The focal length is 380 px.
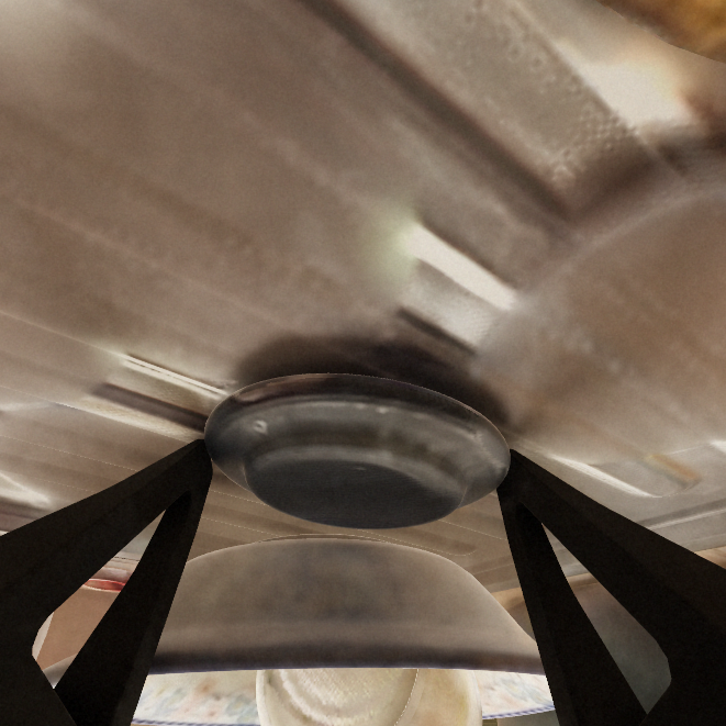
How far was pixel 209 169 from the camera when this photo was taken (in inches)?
2.31

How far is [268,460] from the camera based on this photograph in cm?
9.6

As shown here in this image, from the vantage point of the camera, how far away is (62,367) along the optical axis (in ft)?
0.318

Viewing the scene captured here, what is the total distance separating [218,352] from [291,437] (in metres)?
0.027

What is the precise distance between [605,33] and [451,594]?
149mm

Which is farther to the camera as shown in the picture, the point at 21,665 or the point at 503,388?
the point at 503,388

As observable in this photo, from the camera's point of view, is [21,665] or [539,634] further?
[539,634]

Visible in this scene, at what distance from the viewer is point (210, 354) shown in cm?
9.1

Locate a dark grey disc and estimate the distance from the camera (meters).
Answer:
[421,439], 0.092 meters

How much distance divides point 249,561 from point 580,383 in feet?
0.392

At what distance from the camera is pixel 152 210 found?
0.062 m

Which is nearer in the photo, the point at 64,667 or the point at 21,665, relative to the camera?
the point at 21,665

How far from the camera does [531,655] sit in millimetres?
112

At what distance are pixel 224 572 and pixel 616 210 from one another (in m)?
0.149

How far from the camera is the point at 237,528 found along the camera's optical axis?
0.190 metres

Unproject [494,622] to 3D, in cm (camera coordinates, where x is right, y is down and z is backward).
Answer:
(4.4, 8.6, -13.4)

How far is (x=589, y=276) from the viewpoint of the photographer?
71 millimetres

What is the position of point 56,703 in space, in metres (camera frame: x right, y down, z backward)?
(-0.049, 0.054, -0.063)
